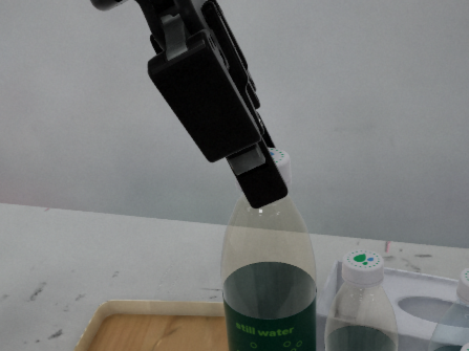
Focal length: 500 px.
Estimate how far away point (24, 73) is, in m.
1.049
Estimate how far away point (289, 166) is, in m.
0.277
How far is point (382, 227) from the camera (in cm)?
91.3
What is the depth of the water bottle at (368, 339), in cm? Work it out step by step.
Real size ~ 6.0 cm
Edges: (324, 339), (398, 339)
Size in the image = 398 - 324 = 74 px
Distance from the camera = focal length * real size / size in the image = 500 * 6.0 / 74 = 40.5 cm
